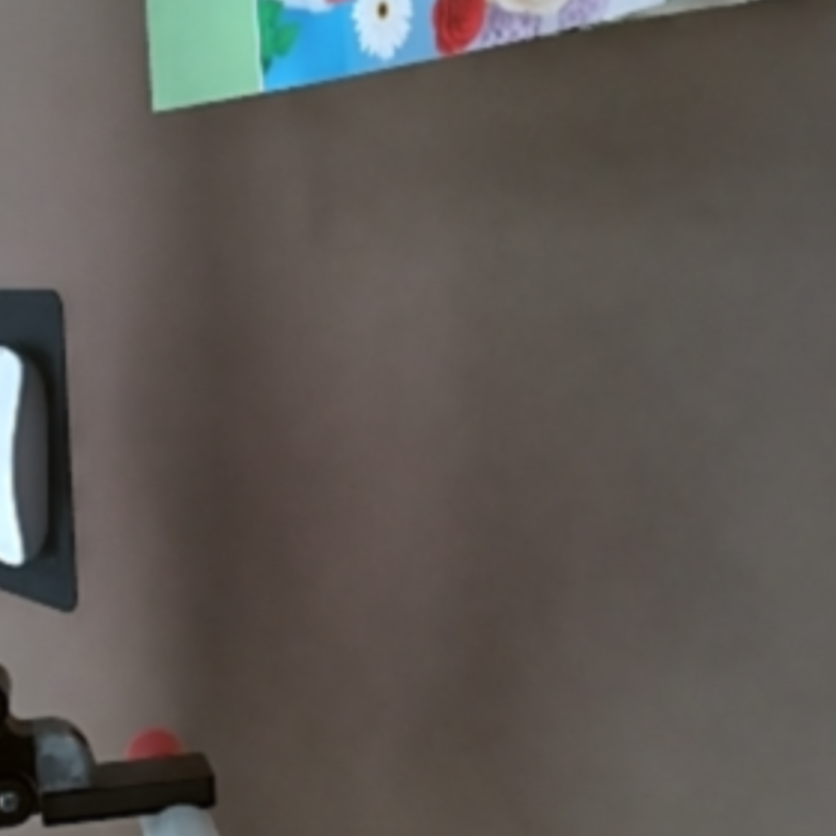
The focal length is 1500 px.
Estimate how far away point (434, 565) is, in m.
0.540
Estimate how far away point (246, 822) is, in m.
0.654
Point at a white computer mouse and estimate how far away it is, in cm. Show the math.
Pixel: (16, 521)
Edges: (2, 347), (2, 561)
Apparent size = 561 - 347 = 214 px
Real size ≈ 11.1 cm
Depth = focal length × real size / apparent size = 1500 × 11.1 / 214 = 77.8 cm
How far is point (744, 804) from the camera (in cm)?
44.3
